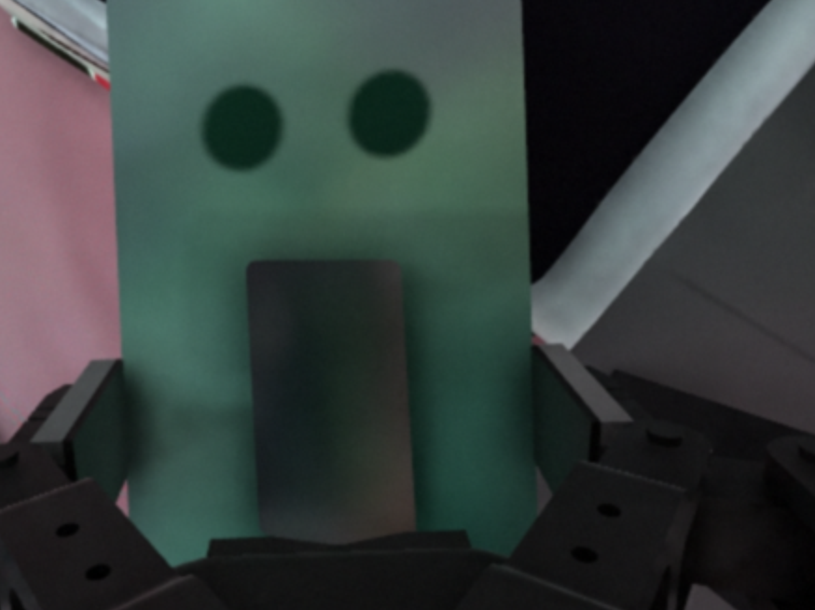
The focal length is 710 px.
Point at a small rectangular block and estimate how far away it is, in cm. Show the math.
Pixel: (314, 331)
Edges: (252, 404), (408, 396)
Size in the image = √((408 − 252)² + (404 − 396)²) = 156 px
Physical size ≈ 3.0 cm
Depth = focal length × physical size / size in the image = 710 × 3.0 / 156 = 13.7 cm
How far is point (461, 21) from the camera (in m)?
0.141
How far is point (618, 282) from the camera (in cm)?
23.0
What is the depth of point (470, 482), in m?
0.141
